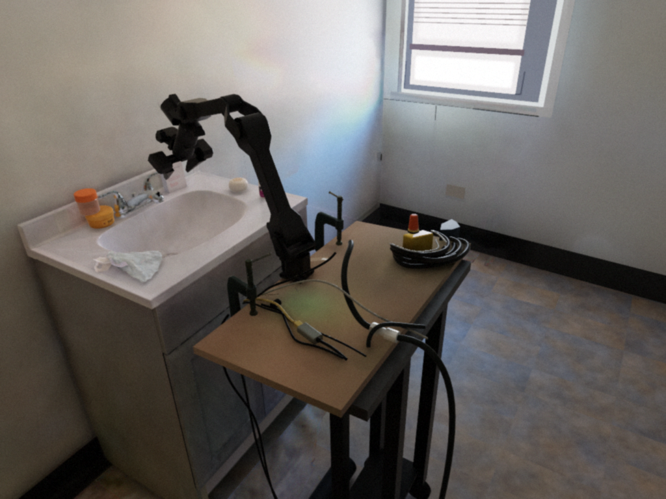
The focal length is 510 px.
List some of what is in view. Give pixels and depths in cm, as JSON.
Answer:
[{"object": "chrome faucet", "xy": [140, 203], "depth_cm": 144.8}, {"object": "crumpled tissue", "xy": [139, 261], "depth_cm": 118.4}]

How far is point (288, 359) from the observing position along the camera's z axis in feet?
3.230

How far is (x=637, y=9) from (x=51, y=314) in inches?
94.27

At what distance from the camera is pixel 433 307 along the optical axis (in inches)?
45.70

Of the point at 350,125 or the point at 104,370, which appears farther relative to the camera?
the point at 350,125

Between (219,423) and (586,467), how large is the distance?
1.210m

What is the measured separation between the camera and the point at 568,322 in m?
2.336

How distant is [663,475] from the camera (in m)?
1.650

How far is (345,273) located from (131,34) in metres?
0.947

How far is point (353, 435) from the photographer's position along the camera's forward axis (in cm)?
180.6

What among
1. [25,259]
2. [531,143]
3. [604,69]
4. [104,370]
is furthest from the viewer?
[531,143]

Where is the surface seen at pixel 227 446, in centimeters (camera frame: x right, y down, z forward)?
(-31.3, 58.4, 149.6)

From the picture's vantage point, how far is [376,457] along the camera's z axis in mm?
1553

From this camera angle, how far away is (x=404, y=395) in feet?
3.579

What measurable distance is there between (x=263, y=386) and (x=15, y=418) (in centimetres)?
69.2

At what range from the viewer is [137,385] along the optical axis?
133.4 centimetres

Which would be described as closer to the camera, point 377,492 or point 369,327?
point 369,327

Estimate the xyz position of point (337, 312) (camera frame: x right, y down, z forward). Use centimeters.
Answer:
(1.1, 14.0, 111.7)
